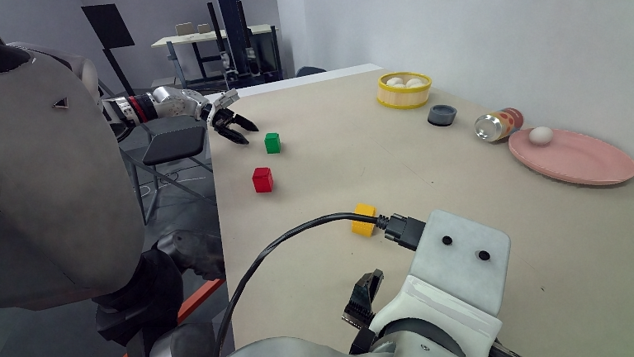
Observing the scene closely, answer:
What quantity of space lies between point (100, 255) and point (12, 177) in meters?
0.131

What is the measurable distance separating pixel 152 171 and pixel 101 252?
1.179 metres

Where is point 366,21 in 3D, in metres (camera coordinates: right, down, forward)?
(0.235, -0.741, 1.105)

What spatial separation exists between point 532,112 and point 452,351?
29.05 inches

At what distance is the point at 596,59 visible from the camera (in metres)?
0.479

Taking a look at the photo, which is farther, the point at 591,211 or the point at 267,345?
the point at 591,211

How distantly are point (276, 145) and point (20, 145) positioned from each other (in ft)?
1.357

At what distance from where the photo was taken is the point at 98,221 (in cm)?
27.4

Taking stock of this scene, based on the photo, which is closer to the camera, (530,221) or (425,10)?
(530,221)

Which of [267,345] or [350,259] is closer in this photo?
[267,345]

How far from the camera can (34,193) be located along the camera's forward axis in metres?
0.205

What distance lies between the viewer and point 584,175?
453 millimetres

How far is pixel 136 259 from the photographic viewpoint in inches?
14.33

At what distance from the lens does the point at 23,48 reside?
0.275m

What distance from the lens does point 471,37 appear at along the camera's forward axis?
27.21 inches

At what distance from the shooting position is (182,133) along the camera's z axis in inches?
58.50

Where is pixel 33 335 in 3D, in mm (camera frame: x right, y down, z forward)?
(-1270, 704, 1050)
